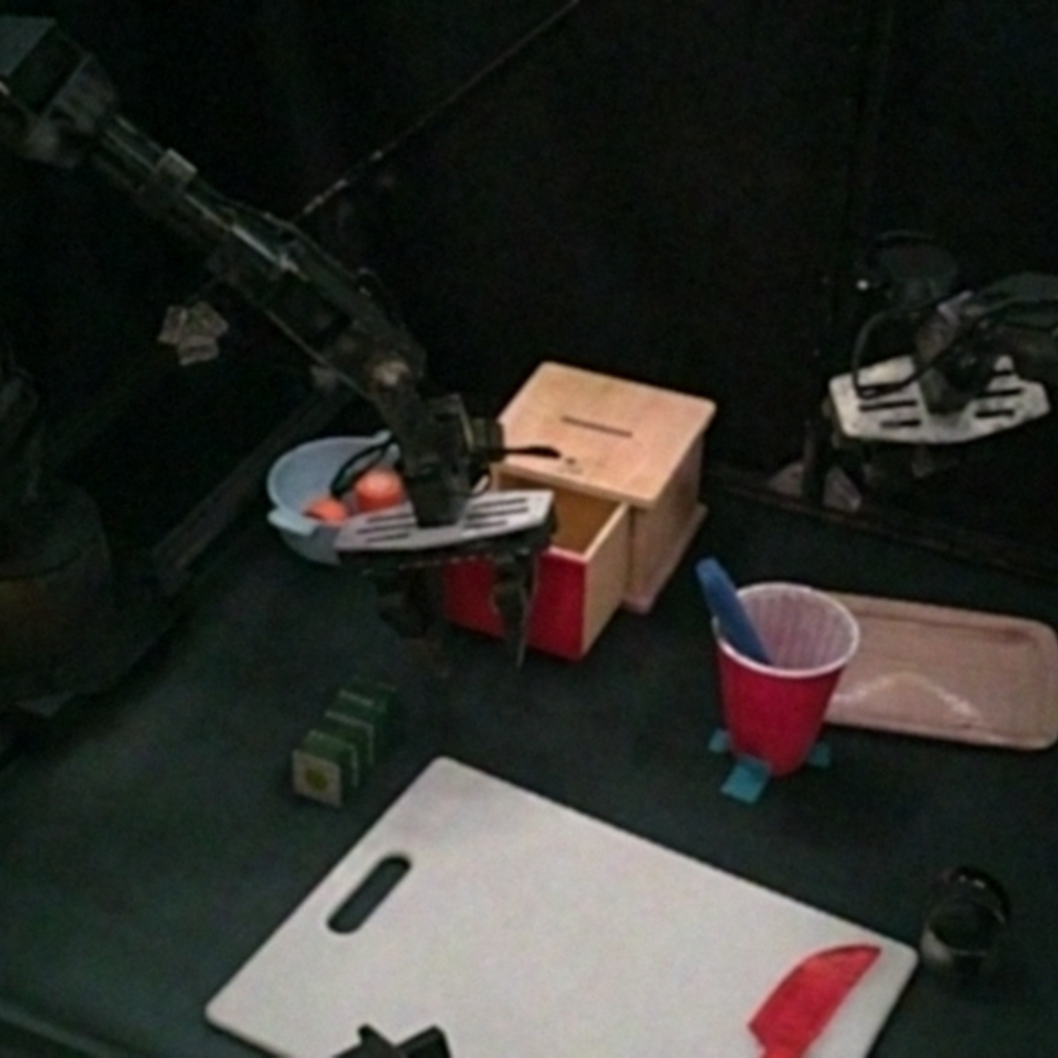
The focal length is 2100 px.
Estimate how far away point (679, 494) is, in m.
1.66
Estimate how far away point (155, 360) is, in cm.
186.9
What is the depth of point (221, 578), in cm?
164.5
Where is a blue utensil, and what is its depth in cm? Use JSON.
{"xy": [741, 644], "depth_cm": 142.8}
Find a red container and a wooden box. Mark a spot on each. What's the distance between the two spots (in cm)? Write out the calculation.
Red container: pixel (805, 660), depth ≈ 148.4 cm
Wooden box: pixel (640, 457), depth ≈ 160.0 cm
Offset across the image ≈ 18.3 cm
Depth offset = 160.0 - 148.4 = 11.6 cm
Total distance = √(offset across the image² + depth offset²) = √(18.3² + 11.6²) = 21.7 cm
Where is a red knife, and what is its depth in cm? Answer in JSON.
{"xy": [836, 975], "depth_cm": 131.1}
